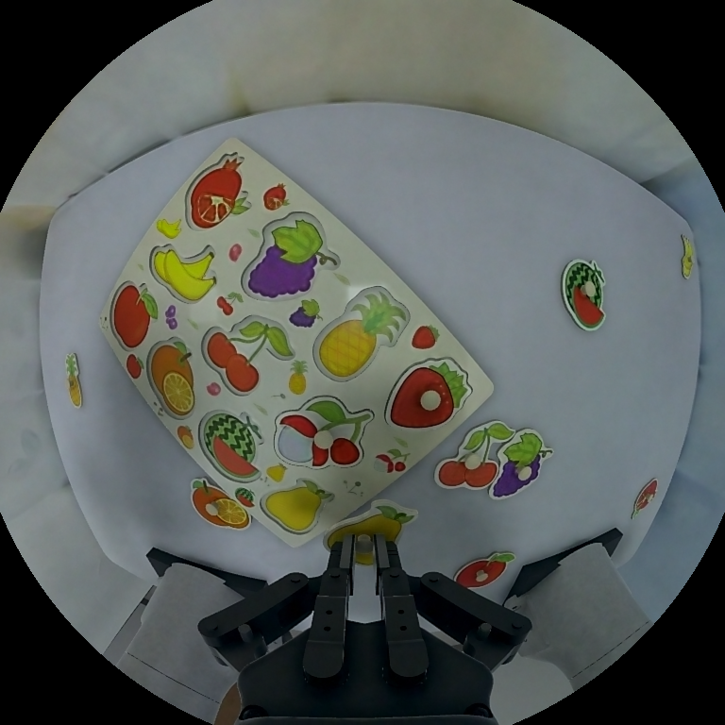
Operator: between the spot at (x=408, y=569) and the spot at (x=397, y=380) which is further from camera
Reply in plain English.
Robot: The farther one is the spot at (x=408, y=569).
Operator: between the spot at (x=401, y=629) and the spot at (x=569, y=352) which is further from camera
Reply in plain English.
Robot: The farther one is the spot at (x=569, y=352).
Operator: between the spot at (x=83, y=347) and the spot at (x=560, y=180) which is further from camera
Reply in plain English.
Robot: The farther one is the spot at (x=83, y=347).
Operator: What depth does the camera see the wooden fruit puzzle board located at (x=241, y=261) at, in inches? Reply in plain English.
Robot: Depth: 6.6 inches.
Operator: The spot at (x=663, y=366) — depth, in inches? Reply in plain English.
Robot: Looks like 7.0 inches.
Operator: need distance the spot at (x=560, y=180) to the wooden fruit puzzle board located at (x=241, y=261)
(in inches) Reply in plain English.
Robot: Straight line: 11.0 inches.
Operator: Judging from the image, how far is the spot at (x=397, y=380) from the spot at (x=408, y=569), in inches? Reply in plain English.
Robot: Around 7.7 inches, point to point.
